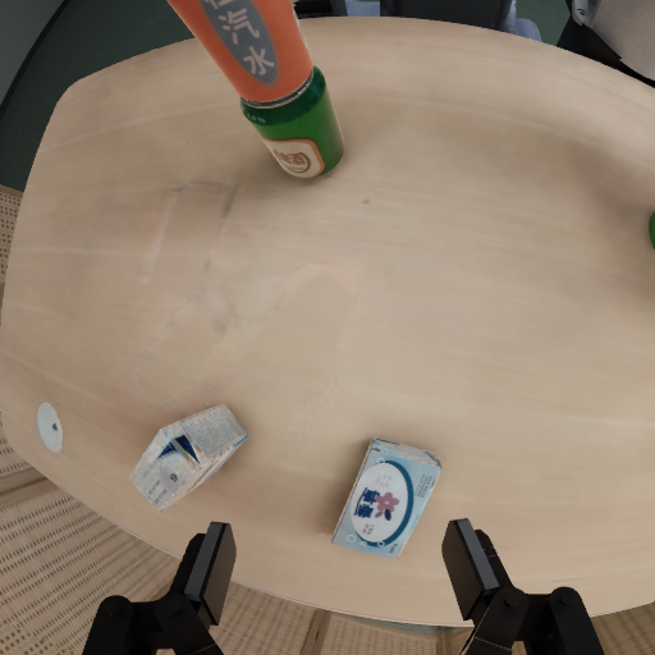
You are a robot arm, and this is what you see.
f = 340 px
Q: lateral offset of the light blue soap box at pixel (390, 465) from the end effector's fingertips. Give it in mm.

45 mm to the right

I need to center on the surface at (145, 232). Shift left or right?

left

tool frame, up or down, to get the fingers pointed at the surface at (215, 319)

up

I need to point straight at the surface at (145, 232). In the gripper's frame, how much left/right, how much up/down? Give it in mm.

213 mm to the left / 133 mm up

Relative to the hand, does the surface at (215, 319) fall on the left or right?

left

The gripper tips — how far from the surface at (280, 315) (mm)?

roughly 212 mm

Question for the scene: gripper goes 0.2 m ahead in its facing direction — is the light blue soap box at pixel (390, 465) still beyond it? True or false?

false

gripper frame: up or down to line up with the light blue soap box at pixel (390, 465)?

down

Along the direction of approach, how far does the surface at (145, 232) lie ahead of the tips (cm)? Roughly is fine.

roughly 26 cm

